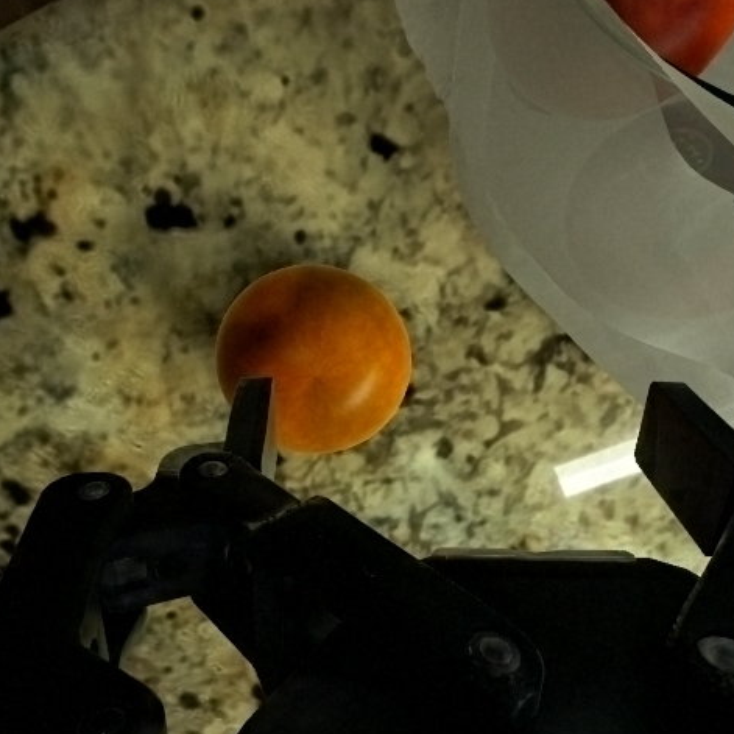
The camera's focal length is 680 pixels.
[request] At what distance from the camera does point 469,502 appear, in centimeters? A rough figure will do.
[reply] 29 cm
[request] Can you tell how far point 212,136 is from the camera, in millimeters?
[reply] 229 mm
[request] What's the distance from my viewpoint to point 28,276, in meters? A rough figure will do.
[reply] 0.24 m
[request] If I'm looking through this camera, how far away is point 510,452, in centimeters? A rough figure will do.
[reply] 28 cm
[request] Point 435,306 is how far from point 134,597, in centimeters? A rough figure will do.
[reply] 17 cm
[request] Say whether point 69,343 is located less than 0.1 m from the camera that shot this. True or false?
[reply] false
